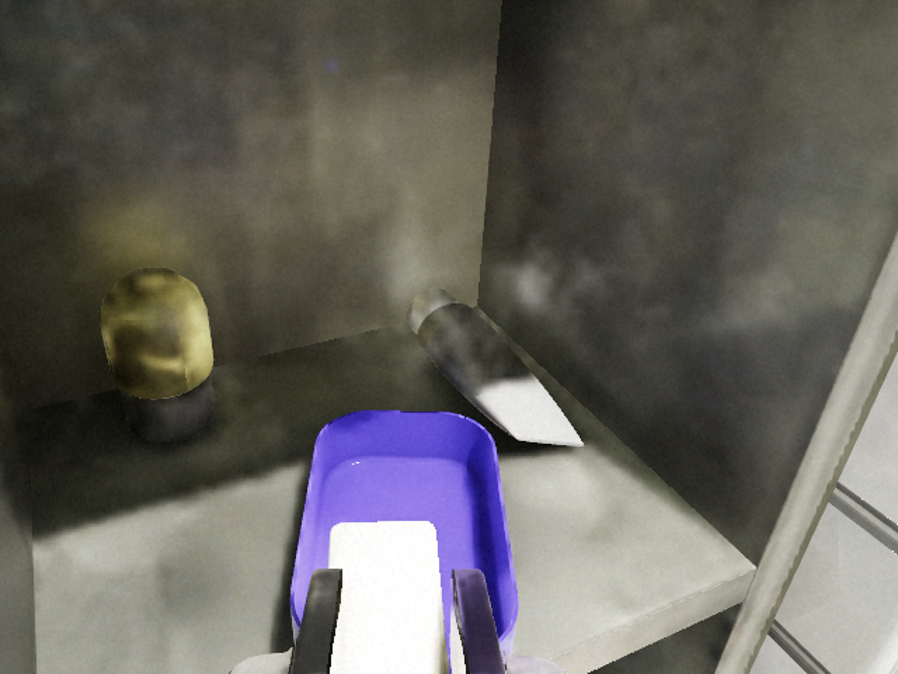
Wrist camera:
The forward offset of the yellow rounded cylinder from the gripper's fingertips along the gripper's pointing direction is 12.5 centimeters.
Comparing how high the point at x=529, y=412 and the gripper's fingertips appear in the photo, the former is higher.
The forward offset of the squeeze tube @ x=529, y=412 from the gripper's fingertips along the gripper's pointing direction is 14.3 centimeters.
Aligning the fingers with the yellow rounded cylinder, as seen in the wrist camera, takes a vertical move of 3.4 centimeters up.
